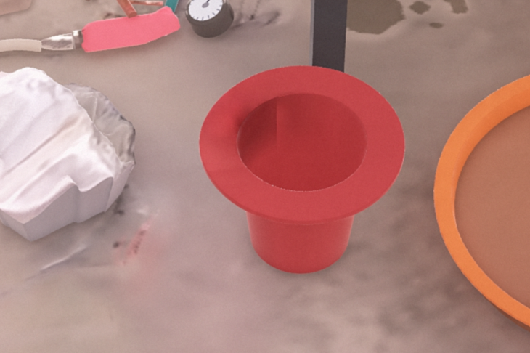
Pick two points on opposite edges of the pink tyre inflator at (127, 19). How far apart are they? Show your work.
True size ~ 12.2 cm
Edge pixels: (84, 26), (173, 13)
Size in the image = sqrt((173 - 84)**2 + (26 - 13)**2) = 90 px
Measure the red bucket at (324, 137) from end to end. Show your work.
True size ~ 22.3 cm
Edge pixels: (247, 222), (352, 76)
Size in the image = sqrt((352 - 247)**2 + (222 - 76)**2) = 180 px
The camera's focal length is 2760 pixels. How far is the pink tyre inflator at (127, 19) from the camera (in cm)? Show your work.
Distance from the camera = focal length * true size / size in the image = 2760 * 12.2 / 90 = 374.1 cm
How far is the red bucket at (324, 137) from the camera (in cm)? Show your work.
Distance from the camera = focal length * true size / size in the image = 2760 * 22.3 / 180 = 341.9 cm
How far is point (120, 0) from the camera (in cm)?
373.8
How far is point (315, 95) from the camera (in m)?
3.421
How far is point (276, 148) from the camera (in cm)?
347.6
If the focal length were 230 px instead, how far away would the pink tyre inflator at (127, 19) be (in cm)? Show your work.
Distance from the camera = focal length * true size / size in the image = 230 * 12.2 / 90 = 31.2 cm
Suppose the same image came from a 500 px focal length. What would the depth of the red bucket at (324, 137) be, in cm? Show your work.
Distance from the camera = focal length * true size / size in the image = 500 * 22.3 / 180 = 61.9 cm
